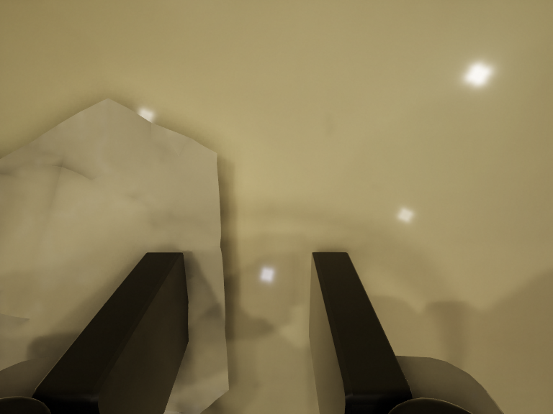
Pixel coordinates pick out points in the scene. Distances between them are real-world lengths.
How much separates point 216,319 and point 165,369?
0.065 ft

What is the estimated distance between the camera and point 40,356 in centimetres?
6.3

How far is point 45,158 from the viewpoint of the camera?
69 mm

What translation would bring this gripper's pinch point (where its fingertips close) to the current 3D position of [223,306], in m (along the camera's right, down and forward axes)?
(-0.006, 0.003, 0.002)

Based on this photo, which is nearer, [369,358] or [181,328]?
[369,358]

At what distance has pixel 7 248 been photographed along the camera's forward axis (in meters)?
0.065

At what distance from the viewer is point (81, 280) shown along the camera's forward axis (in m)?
0.069

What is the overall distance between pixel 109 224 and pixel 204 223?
2.1 centimetres

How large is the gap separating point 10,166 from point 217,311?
0.053 metres

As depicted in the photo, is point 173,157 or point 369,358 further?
point 173,157

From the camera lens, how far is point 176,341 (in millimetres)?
68

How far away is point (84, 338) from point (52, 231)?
3.4 centimetres

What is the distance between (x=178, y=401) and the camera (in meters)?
0.081

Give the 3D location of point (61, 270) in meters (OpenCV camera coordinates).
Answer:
(-0.045, 0.013, 0.068)

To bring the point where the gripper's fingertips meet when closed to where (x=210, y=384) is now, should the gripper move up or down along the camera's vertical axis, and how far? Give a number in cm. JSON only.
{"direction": "down", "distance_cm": 2.4}

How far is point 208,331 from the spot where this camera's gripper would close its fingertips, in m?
0.014

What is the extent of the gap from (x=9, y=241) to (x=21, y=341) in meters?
0.020

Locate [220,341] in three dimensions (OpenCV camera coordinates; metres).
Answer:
(-0.014, 0.033, 0.081)

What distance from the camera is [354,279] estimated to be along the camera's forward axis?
6.1 cm

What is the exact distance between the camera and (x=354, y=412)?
0.038 meters

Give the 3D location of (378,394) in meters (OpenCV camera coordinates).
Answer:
(0.012, 0.022, 0.038)

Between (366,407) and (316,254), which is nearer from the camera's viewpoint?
(366,407)

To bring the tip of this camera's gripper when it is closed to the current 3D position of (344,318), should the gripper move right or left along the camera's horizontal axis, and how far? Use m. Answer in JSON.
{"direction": "right", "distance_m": 0.017}

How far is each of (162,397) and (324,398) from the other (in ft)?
0.095

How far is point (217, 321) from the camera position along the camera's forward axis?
79 millimetres
